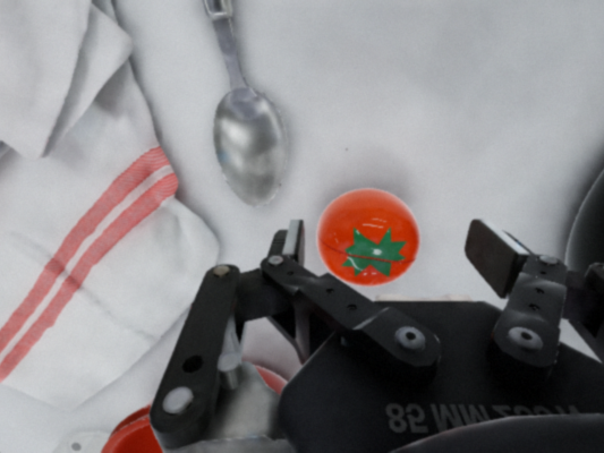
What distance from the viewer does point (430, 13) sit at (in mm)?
152

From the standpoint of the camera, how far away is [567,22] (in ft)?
0.49

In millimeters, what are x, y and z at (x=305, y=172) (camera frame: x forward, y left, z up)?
(190, -3, 33)

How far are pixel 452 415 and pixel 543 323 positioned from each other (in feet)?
0.11

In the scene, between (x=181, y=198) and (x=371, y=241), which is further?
(x=181, y=198)

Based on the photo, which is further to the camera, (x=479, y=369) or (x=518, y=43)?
(x=518, y=43)

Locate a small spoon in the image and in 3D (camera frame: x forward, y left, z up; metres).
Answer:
(249,124), at (0.177, 0.029, 0.059)

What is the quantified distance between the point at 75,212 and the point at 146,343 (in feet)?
0.37

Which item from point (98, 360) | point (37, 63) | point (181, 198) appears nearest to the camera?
point (37, 63)

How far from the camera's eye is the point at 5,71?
138 mm

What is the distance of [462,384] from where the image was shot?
66mm

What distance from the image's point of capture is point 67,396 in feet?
0.91

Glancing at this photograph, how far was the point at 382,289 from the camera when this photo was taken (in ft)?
0.73

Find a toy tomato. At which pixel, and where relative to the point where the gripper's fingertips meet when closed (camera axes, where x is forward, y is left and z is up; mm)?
[368, 256], offset (-4, 8, -17)

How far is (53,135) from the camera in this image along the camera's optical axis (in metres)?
0.15

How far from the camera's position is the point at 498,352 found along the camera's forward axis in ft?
0.21

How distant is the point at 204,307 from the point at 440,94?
16.3 cm

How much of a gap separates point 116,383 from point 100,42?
0.26 meters

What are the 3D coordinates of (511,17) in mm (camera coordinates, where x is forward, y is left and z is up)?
(150, -108, 107)
